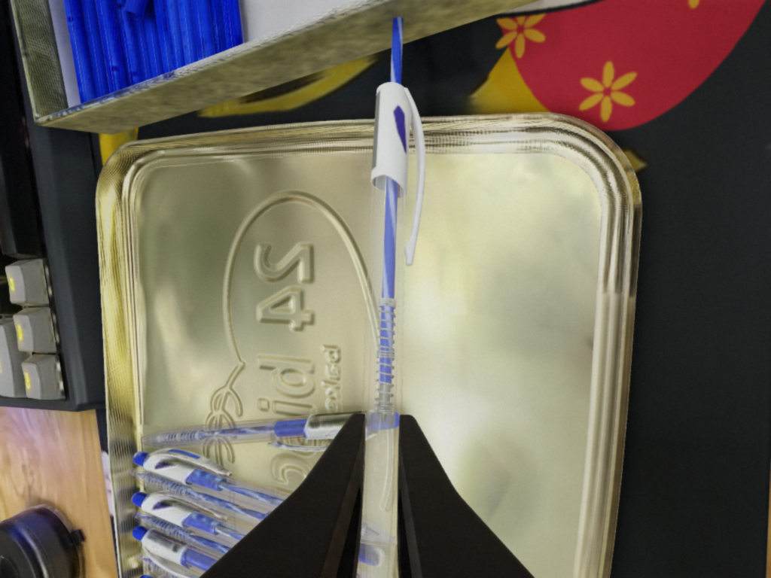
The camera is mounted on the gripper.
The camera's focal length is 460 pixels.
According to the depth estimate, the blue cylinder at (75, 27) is 19.4 cm from the camera.
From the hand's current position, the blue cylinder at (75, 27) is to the left.
